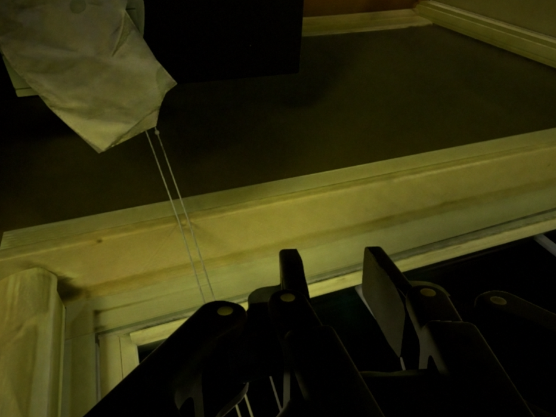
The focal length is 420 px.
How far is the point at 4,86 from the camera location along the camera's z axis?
46.1 centimetres

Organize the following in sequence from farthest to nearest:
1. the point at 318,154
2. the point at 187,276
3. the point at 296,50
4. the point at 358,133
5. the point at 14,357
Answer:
the point at 358,133 > the point at 318,154 > the point at 296,50 > the point at 187,276 > the point at 14,357

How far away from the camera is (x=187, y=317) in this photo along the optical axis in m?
0.411

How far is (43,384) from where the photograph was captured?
313mm

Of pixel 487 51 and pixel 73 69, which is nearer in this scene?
pixel 73 69

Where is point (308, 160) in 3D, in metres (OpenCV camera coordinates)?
(0.045, -0.070, 0.605)

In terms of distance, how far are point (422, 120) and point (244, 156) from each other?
0.326 meters

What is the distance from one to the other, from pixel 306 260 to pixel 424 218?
0.597 feet

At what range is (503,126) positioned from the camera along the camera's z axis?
70.5 cm

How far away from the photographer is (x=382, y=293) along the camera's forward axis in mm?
148

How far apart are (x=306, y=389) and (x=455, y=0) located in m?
1.393

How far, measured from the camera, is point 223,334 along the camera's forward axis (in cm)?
10.9

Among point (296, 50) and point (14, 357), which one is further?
point (296, 50)

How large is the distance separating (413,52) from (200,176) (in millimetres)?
731

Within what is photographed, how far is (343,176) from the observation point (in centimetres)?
54.4

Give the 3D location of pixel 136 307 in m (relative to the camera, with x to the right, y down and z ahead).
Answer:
(-0.146, 0.102, 0.431)

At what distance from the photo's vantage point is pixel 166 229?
1.384 feet
